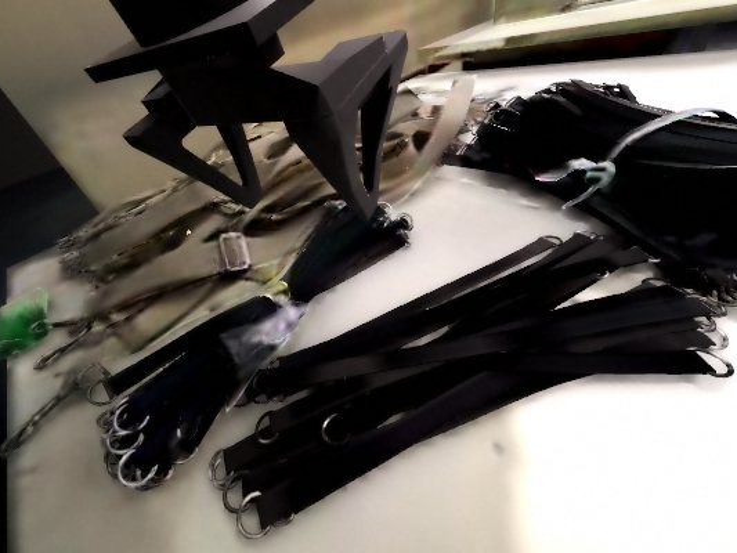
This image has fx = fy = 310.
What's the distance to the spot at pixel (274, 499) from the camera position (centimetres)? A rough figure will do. approx. 19 centimeters
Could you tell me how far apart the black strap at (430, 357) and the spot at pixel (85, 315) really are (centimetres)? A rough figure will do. approx. 43 centimeters
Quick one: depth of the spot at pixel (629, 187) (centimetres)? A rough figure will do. approx. 33 centimeters
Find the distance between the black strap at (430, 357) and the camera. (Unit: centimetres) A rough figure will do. approx. 24 centimeters
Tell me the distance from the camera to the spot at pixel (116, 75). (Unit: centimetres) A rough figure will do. approx. 12 centimeters
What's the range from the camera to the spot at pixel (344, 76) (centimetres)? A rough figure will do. approx. 10 centimeters
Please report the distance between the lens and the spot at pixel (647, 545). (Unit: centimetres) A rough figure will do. approx. 17 centimeters
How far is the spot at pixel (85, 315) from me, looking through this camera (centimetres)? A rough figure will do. approx. 36 centimeters
